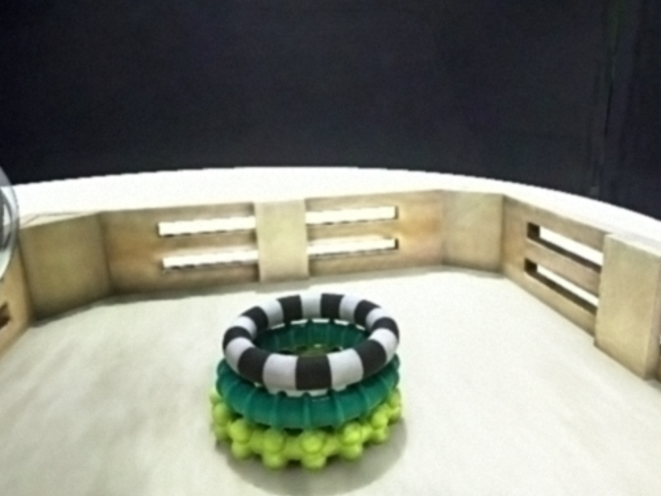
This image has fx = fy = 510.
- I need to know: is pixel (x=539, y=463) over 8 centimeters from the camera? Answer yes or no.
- yes
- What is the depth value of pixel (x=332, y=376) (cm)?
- 15.0 centimeters
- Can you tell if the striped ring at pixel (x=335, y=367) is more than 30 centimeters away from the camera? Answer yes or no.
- no
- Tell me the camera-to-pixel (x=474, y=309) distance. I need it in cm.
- 26.5 centimeters
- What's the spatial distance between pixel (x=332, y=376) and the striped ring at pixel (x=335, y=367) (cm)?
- 0.3 centimeters
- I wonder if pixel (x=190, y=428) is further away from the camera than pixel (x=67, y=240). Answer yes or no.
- no
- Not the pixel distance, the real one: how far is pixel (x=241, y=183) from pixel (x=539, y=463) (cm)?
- 60.9 centimeters
